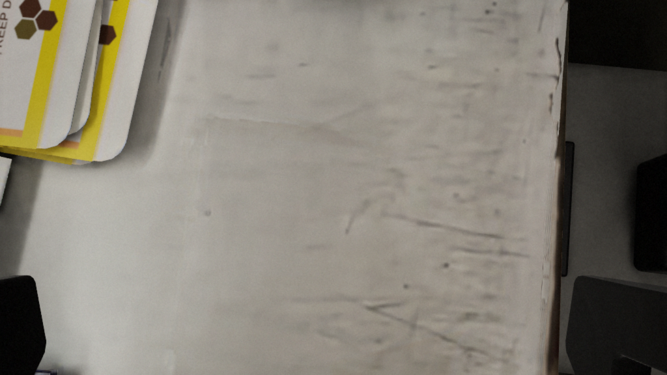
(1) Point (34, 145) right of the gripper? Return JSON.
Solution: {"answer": false}
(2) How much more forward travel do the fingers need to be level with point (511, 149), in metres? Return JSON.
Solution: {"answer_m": 0.165}
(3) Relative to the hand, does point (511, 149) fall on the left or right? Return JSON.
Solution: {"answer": "right"}
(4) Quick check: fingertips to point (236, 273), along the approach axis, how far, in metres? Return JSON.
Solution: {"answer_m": 0.145}
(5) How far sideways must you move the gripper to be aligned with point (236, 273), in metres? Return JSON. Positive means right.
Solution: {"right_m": -0.040}
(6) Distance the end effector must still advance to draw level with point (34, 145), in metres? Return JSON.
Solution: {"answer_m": 0.154}
